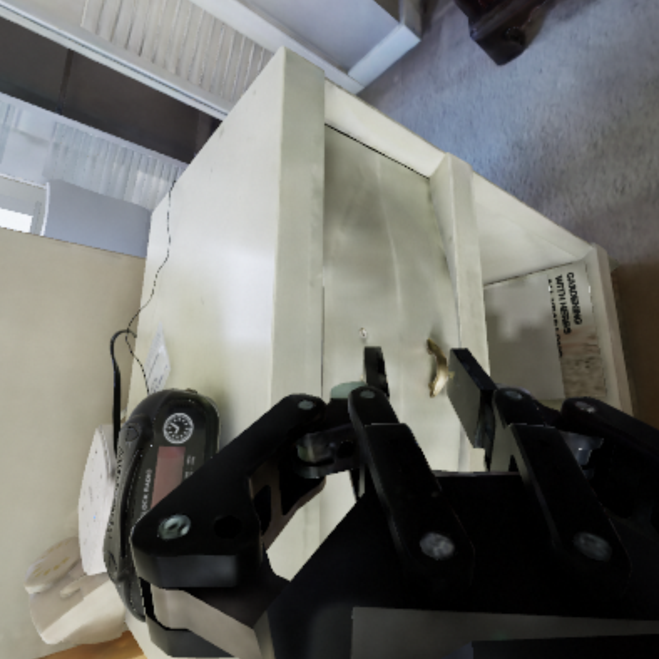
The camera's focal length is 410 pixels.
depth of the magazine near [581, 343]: 62.4 cm.
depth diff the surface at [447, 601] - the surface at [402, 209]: -30.9 cm.
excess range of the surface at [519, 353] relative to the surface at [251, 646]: 62.8 cm.
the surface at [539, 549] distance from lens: 7.6 cm.
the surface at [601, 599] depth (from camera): 6.6 cm.
